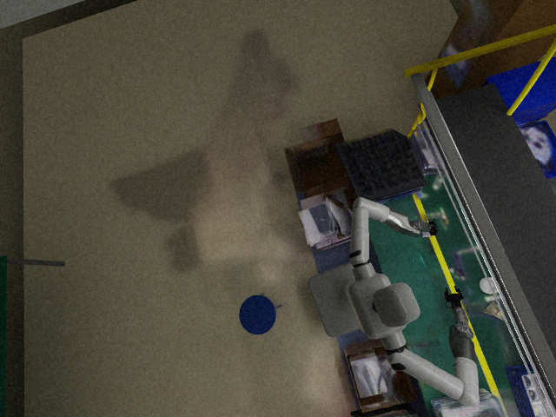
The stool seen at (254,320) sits 7 feet from the camera.
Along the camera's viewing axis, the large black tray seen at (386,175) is 6 feet out.
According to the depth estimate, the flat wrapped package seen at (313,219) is 7 feet from the camera.
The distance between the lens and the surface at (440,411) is 5 feet.
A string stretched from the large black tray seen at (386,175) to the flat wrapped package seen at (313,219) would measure 2 feet.
